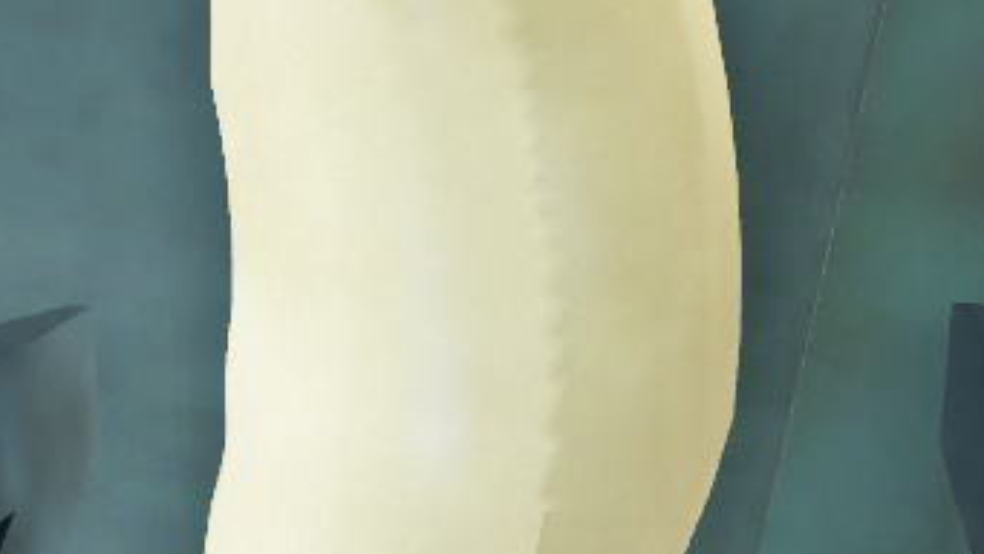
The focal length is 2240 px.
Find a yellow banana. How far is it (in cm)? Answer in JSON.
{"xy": [555, 313], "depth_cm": 14.5}
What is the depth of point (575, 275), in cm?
14.5
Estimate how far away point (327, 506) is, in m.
0.153
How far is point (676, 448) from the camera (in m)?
0.154
